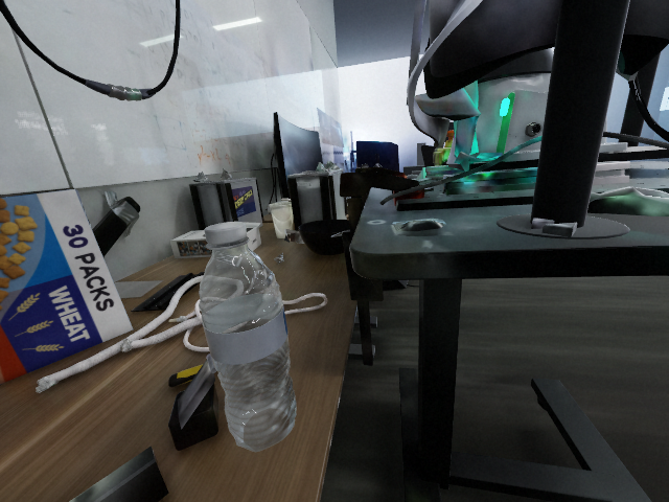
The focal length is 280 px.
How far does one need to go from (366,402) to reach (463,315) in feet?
2.53

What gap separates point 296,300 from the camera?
46.1cm

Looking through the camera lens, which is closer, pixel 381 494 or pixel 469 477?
pixel 469 477

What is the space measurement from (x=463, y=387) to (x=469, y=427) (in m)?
0.17

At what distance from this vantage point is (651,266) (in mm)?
166

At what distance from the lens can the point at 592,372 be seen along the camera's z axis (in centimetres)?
104.6

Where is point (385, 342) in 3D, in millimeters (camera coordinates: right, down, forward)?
(241, 435, 1317)

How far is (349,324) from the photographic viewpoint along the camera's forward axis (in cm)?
42.4

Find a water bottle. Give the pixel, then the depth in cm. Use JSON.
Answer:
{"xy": [250, 396], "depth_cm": 22.2}

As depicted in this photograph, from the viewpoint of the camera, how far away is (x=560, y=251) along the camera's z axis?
6.75 inches

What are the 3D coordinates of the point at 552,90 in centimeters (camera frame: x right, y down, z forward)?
(15.1, -11.1, 19.2)

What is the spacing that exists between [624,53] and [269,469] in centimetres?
44.2

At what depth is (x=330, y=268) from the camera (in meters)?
0.65

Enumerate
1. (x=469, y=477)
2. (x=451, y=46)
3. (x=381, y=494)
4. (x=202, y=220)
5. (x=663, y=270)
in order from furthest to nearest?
(x=202, y=220) → (x=381, y=494) → (x=469, y=477) → (x=451, y=46) → (x=663, y=270)

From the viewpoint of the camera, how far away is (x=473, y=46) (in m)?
0.21

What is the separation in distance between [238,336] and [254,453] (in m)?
0.13

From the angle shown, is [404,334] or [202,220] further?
[404,334]

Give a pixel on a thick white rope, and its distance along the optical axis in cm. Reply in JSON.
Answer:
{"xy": [49, 382], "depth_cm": 34.4}

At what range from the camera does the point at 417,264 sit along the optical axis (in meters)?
0.19
